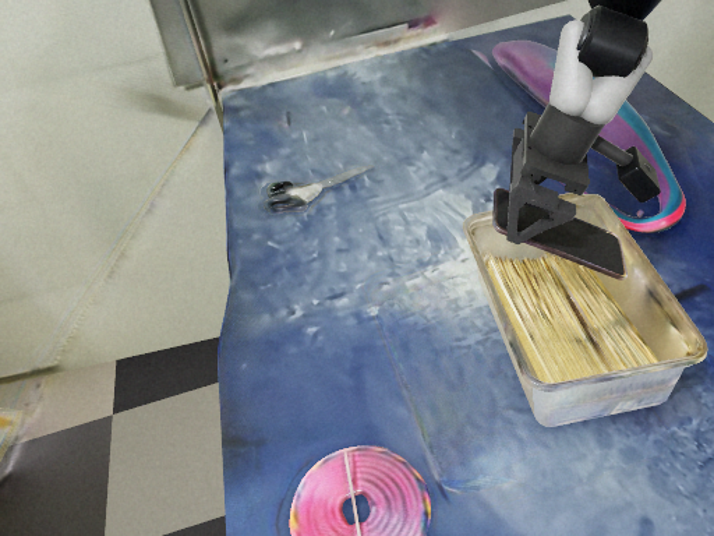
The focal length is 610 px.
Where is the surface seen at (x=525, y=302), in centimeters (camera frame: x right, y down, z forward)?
(21.5, 4.4, 77.3)

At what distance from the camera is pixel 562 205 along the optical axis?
1.950 feet

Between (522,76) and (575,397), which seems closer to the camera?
(575,397)

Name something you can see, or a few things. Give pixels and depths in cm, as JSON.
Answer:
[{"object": "scissors", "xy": [299, 201], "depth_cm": 105.9}, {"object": "black smartphone", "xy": [573, 236], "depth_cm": 68.5}, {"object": "pink spiral lollipop", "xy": [322, 517], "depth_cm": 64.3}]

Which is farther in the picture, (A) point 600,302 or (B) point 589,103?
(A) point 600,302

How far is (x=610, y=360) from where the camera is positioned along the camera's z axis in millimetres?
716

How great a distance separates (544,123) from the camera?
58.3cm

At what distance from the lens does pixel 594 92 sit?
1.825 feet

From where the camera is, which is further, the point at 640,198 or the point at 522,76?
the point at 522,76

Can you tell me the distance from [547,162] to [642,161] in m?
0.101

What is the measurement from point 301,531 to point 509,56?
1.010m

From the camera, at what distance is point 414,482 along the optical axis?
0.654 m

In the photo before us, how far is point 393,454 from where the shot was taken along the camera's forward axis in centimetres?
68.2

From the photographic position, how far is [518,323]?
2.490 ft

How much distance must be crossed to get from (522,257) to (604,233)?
157mm

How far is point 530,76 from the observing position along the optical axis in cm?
117.6

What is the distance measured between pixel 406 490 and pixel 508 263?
0.341 meters

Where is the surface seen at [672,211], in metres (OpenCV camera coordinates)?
(0.453, -0.081, 0.867)
